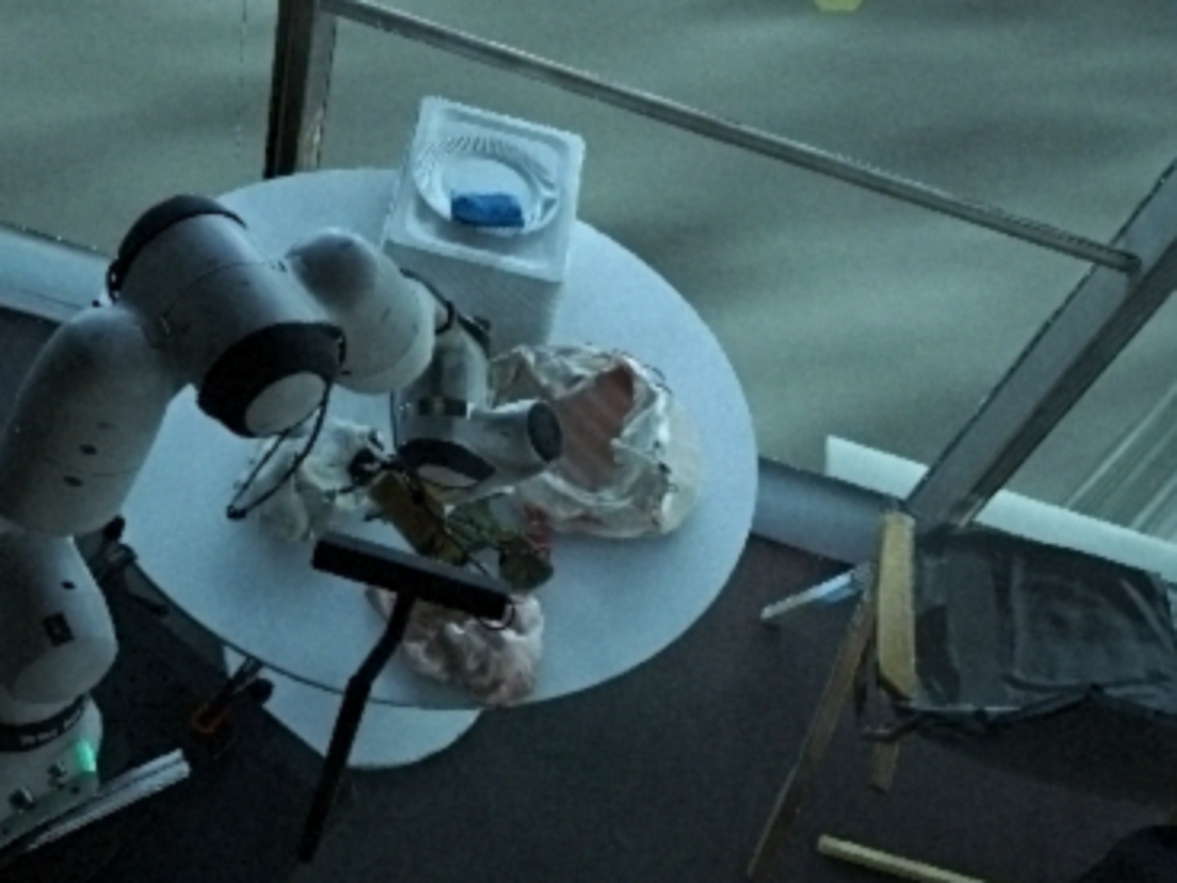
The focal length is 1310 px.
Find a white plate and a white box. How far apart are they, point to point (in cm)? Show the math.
White plate: at (526, 177), depth ≈ 202.6 cm
White box: at (526, 302), depth ≈ 192.5 cm
Offset in the image plane ≈ 20.7 cm
Depth offset = 202.6 - 192.5 = 10.1 cm
Straight-line distance = √(offset in the image plane² + depth offset²) = √(20.7² + 10.1²) = 23.0 cm
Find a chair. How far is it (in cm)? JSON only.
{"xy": [945, 663], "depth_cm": 234.9}
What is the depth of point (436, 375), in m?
1.380
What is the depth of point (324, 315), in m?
1.050
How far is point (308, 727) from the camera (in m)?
2.358
